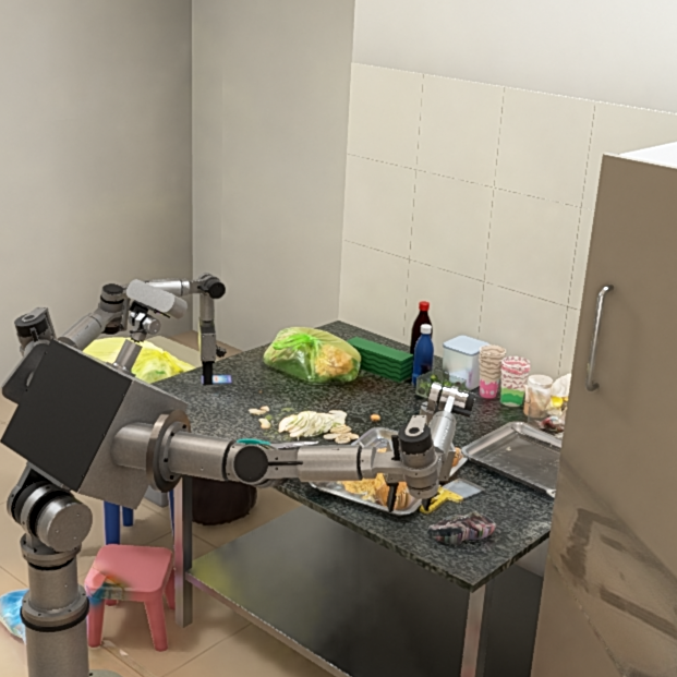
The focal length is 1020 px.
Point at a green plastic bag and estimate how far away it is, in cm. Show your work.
Location: (302, 359)
Edge pixels: (273, 342), (358, 370)
Span in the image = sqrt((358 - 273)^2 + (370 - 342)^2) = 89 px
True span: about 28.0 cm
Distance = focal length * true span / span in the image = 1020 * 28.0 / 89 = 320.9 cm
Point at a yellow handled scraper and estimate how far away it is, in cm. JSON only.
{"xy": [458, 487], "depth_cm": 254.6}
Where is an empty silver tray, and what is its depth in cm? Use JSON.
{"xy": [532, 469], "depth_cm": 266.9}
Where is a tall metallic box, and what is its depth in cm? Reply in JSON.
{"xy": [615, 654], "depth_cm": 228.7}
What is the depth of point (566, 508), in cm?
228.6
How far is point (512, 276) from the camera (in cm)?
310.2
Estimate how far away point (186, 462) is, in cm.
196.8
